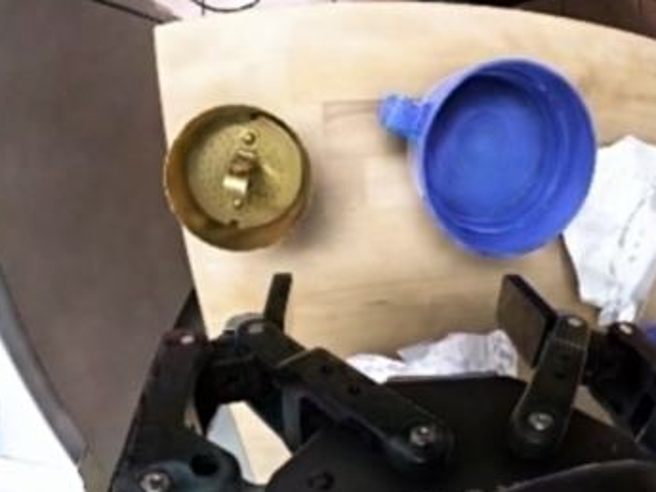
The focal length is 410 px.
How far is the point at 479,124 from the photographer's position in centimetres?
22.9

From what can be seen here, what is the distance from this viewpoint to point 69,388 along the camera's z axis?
0.371 meters

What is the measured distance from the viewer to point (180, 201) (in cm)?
18.9

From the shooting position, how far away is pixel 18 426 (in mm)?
315

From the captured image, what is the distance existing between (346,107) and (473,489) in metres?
0.207

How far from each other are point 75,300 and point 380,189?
382 millimetres

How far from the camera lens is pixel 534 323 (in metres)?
0.127

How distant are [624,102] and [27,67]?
0.544 metres

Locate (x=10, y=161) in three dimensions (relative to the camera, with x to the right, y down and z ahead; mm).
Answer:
(-307, -84, 305)

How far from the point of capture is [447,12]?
0.206 metres

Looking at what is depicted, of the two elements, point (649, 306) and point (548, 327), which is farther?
point (649, 306)

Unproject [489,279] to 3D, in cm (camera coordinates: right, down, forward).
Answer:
(11.6, 2.4, 27.7)

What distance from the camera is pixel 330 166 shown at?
240mm

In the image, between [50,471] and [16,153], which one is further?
[50,471]

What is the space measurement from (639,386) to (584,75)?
0.722 feet

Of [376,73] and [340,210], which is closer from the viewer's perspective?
[376,73]

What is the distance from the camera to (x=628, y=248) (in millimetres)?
272

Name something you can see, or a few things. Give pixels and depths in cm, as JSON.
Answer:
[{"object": "gold container", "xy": [182, 193], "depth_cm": 19.2}, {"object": "blue cup", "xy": [531, 132], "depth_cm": 23.1}, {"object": "gold coffee filter press", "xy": [250, 153], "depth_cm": 19.1}]
